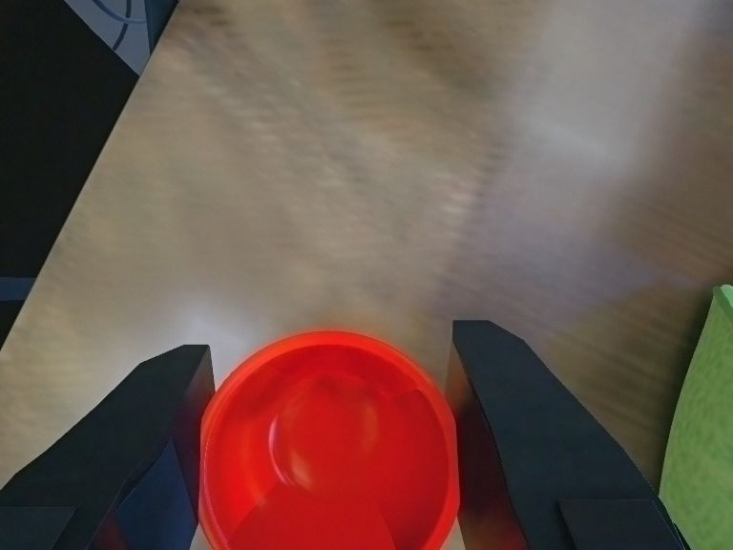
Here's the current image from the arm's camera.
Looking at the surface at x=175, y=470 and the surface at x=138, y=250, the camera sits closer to the surface at x=175, y=470.
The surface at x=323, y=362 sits 9.7 cm from the camera.
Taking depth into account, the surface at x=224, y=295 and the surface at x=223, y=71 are 6.8 cm apart.
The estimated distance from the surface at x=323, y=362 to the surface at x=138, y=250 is 7.7 cm.
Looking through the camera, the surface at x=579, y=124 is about 14.1 cm away.
